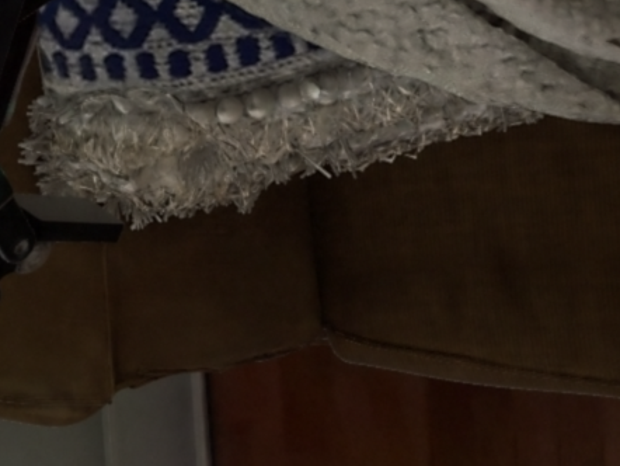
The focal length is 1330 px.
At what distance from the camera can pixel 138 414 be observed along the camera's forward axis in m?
1.632

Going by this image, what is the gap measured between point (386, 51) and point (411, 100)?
0.062 m

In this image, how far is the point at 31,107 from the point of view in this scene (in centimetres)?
89.0

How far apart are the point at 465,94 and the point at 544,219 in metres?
0.153

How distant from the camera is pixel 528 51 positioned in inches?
33.23

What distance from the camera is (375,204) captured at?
1.039m

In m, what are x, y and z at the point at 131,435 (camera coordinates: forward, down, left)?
(1.619, 0.247, 0.218)

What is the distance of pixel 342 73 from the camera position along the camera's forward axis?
0.861m

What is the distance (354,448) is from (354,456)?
0.034 ft

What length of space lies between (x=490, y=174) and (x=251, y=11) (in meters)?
0.255

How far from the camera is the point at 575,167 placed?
950mm

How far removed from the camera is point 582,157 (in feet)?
3.108

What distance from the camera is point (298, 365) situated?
5.444ft

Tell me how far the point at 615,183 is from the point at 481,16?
0.179 meters

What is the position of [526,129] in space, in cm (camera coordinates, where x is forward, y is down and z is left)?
(96.7, -7.5, -15.7)

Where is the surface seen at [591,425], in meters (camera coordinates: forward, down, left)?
(1.452, 0.209, -0.304)

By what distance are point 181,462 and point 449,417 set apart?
0.367 m

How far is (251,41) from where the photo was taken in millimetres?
842
